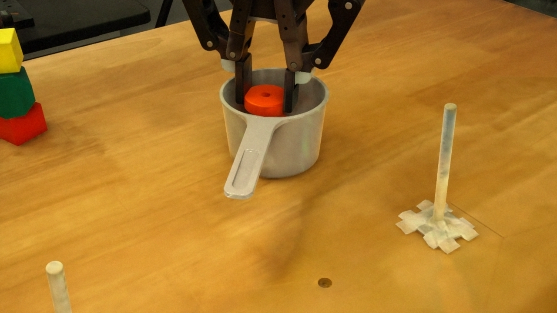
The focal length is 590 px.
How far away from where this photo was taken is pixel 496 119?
547 mm

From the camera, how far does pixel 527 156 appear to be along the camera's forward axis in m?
0.496

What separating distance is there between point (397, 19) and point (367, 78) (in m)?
0.172

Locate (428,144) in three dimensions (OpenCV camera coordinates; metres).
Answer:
(0.130, -0.010, 0.512)

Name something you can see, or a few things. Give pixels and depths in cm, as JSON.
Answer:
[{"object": "white post", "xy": [54, 267], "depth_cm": 25.4}]

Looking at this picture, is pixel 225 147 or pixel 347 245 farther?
pixel 225 147

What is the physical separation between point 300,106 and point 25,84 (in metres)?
0.228

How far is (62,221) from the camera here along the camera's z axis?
42.8 cm

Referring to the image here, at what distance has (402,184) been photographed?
0.465 metres

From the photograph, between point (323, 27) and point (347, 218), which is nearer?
point (347, 218)

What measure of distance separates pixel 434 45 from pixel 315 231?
0.354 metres

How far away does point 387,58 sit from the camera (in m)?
0.656

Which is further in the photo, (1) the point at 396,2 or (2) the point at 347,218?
(1) the point at 396,2

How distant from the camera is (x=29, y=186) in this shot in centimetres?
46.3

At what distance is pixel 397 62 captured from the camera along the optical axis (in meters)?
0.646

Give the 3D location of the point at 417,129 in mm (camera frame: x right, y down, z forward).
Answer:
(125, -24, 532)

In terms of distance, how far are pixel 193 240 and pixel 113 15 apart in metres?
0.508

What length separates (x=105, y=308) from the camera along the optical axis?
0.362m
